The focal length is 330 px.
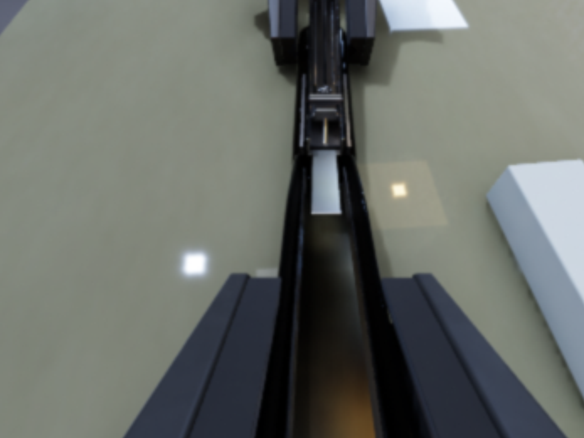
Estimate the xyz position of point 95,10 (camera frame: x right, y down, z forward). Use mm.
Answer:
(-130, -141, 229)

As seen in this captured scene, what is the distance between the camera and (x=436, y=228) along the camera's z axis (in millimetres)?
127

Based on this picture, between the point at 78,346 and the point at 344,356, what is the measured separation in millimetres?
92

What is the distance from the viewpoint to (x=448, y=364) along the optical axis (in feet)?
0.163

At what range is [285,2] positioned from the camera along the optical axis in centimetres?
16.7

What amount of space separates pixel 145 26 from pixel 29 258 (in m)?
0.163

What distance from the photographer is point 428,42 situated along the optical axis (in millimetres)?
193

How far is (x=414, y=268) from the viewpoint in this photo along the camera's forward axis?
119 mm

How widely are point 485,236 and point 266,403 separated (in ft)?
0.358

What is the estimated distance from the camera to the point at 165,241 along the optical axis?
5.20 inches

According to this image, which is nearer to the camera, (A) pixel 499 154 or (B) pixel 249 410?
(B) pixel 249 410

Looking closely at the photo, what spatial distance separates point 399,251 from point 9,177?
17.1 centimetres

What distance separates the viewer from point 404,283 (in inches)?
2.83

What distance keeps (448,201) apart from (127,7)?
9.63 inches

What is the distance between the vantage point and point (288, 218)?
9.3 cm

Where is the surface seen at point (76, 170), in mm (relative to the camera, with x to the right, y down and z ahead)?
(-95, -22, 154)

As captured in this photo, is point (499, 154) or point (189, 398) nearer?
point (189, 398)

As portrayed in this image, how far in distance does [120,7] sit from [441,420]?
288 mm

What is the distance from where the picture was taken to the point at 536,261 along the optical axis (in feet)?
0.345

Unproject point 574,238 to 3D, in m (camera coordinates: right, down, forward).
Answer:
(0.092, 0.006, 0.098)
